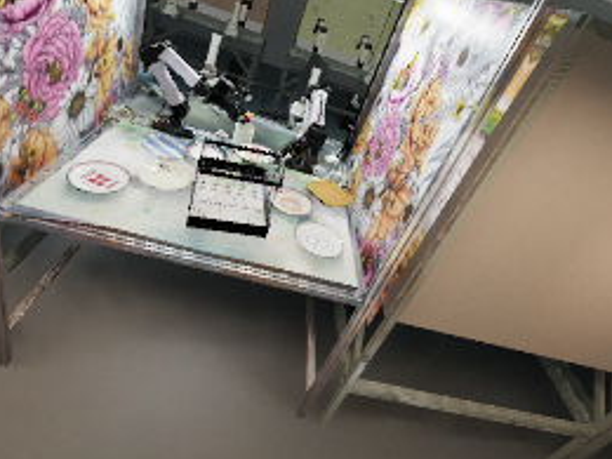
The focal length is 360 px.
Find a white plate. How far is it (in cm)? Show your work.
Location: (321, 241)
Edge pixels: (296, 228), (343, 251)
Size in pixels = √((343 − 296)² + (251 − 228)²) = 52 px
Actual size ≈ 19.9 cm
Distance = focal length × actual size / size in pixels = 360 × 19.9 / 52 = 137.8 cm
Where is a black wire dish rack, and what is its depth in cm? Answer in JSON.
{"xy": [236, 224], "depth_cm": 122.7}
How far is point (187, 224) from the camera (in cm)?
119.9
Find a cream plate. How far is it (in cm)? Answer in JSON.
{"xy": [161, 170], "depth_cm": 143.6}
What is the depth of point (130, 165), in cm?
141.2
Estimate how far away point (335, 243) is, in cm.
140.7
